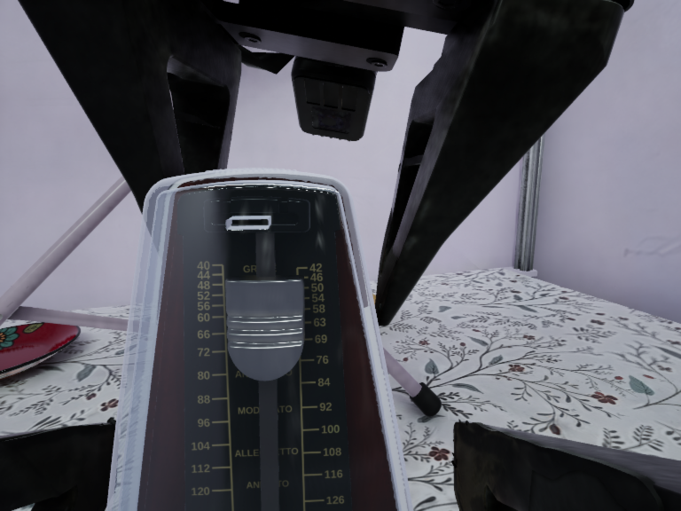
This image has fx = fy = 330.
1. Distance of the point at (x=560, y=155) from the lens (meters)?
That's 0.704 m.
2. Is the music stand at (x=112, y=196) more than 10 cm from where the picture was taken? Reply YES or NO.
YES
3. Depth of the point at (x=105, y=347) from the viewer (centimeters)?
Roughly 43.0 cm.
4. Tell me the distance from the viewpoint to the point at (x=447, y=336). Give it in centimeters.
The depth is 43.4 cm.
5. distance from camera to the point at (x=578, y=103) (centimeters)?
The point at (x=578, y=103) sits about 65.7 cm away.
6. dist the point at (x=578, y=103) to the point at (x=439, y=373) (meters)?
Approximately 0.643 m.
